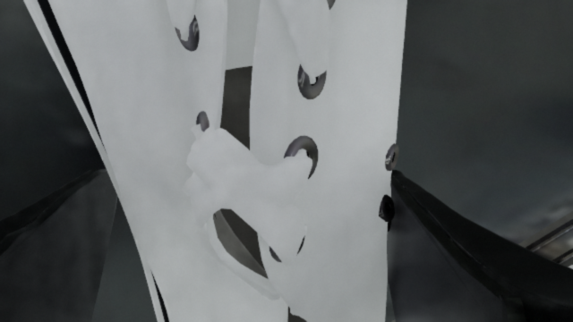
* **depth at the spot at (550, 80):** 264 millimetres.
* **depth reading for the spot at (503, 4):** 233 millimetres.
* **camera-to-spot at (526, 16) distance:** 239 millimetres.
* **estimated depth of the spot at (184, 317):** 143 millimetres.
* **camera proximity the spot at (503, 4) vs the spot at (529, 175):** The spot at (503, 4).
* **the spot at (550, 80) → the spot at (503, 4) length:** 55 millimetres.
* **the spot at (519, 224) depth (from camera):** 327 millimetres.
